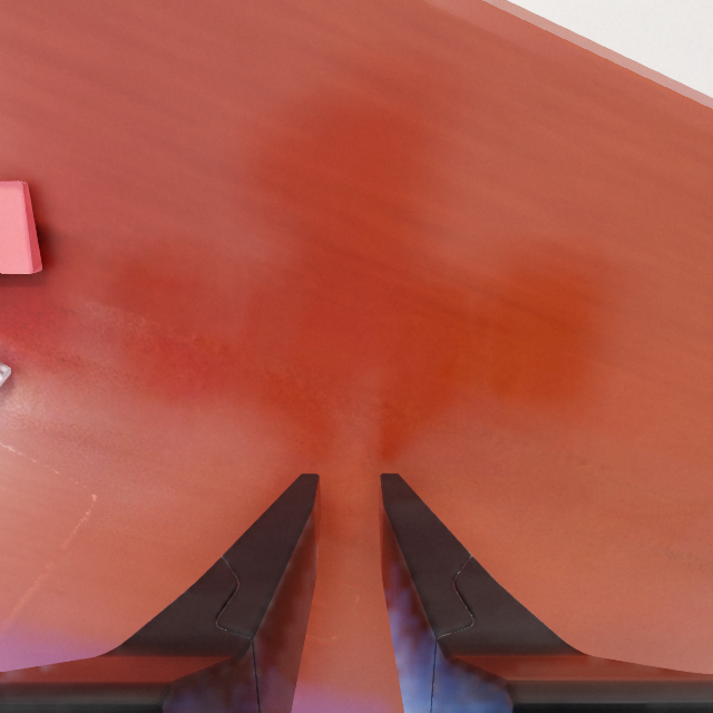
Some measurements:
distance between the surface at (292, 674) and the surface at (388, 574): 2 cm
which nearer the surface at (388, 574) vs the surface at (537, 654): the surface at (537, 654)
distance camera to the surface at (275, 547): 8 cm
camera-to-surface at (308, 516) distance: 10 cm
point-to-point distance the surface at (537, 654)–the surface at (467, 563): 2 cm
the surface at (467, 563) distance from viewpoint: 8 cm
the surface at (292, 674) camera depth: 9 cm
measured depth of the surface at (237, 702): 6 cm
